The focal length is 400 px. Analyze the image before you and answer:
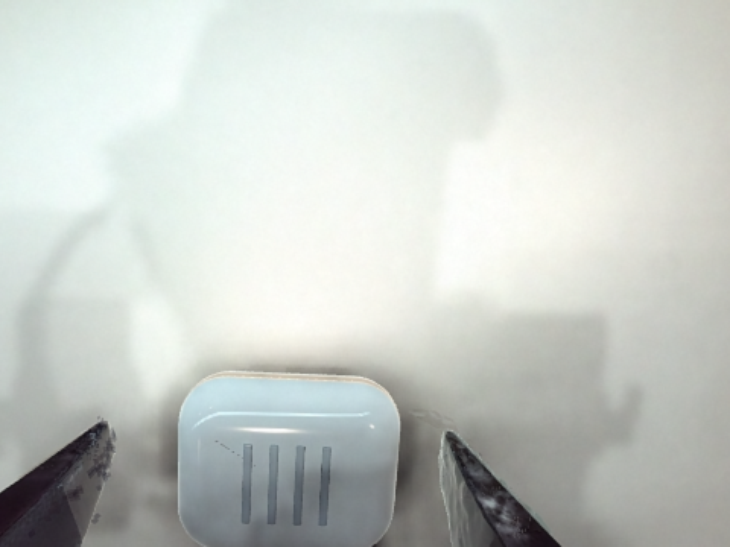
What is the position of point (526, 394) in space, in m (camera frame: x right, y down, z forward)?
(0.046, 0.034, 0.120)

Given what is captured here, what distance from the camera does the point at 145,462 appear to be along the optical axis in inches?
4.32

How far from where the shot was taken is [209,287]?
0.106 metres

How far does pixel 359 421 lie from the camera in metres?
0.093

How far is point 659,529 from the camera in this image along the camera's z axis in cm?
13.0

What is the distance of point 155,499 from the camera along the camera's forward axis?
0.365 ft

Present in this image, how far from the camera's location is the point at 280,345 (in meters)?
0.110

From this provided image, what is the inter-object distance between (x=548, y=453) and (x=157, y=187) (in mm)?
133

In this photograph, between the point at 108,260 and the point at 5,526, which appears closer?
the point at 5,526

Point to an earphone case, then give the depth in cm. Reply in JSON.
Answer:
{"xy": [259, 491], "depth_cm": 9.1}

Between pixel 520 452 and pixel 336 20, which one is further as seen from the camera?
pixel 520 452

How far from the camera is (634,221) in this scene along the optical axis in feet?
0.383

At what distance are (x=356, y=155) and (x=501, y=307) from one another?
58 millimetres

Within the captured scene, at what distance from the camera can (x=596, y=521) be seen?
0.127 m

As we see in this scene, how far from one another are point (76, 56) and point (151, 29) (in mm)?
20

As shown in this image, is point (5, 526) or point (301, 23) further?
point (301, 23)

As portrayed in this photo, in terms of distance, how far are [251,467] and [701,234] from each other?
5.26 inches

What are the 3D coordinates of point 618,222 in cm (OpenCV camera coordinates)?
(6.8, -1.4, 11.6)
